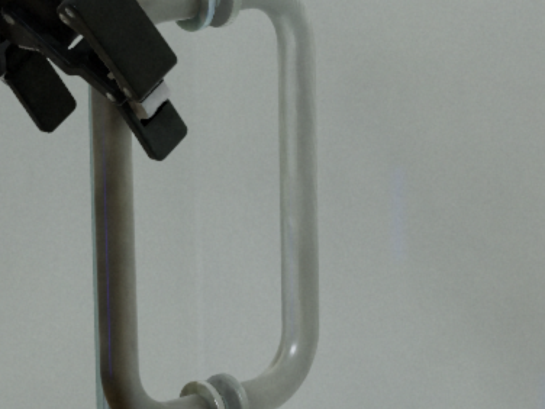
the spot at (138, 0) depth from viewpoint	182 cm
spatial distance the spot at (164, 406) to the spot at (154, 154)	15 cm
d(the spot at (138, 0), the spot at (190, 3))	3 cm
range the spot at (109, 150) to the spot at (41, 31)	8 cm
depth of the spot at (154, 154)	178 cm
